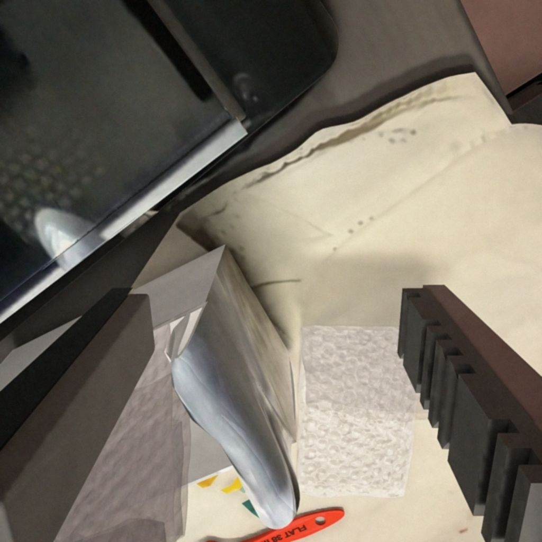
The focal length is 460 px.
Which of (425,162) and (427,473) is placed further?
(427,473)

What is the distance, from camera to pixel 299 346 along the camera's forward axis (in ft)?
1.128

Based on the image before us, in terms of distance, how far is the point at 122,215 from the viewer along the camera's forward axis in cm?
21.1

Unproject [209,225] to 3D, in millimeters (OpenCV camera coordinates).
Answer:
(-42, -31, 315)

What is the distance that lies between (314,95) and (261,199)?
73 mm

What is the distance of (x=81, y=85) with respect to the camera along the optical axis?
0.639 ft

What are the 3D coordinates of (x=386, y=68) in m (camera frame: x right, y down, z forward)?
(0.070, -0.124, 0.284)

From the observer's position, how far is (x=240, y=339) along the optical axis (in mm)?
254

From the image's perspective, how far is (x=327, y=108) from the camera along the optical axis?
0.292 metres

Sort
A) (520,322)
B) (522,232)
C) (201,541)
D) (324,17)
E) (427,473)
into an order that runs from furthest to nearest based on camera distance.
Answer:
(201,541)
(427,473)
(520,322)
(522,232)
(324,17)

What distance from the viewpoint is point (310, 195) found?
30.7cm

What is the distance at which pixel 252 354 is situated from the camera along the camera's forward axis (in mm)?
260

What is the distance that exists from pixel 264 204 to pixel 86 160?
0.130 metres

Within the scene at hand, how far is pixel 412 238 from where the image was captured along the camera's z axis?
0.315 meters

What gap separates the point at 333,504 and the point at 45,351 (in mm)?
392

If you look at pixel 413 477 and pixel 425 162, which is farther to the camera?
pixel 413 477

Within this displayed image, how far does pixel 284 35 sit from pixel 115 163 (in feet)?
0.421
